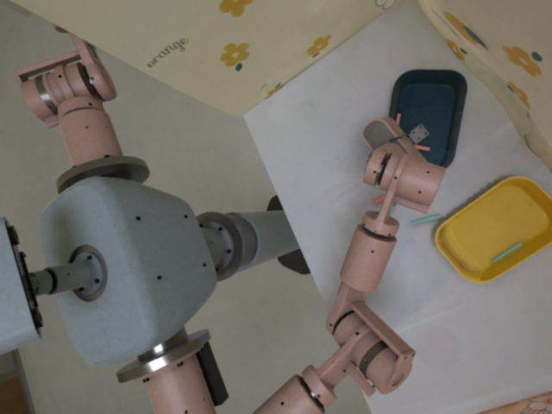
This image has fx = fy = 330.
Question: How much larger is the depth of the yellow storage box at (x=489, y=217) than that of the surface at (x=428, y=204)? Use cm.
Answer: 32.5

Question: please estimate depth for the surface at (x=360, y=320)
Use cm.
Answer: 54.7

Question: Does the surface at (x=195, y=249) sit beyond the 160 centimetres mark from the camera? (yes/no)
Answer: No

Question: Next, the distance between the yellow storage box at (x=489, y=217) and the surface at (x=9, y=248). Use cm.
Answer: 92.4

Question: how far away is the surface at (x=9, y=248) from the camera in this shot
Use cm.
Answer: 38.4

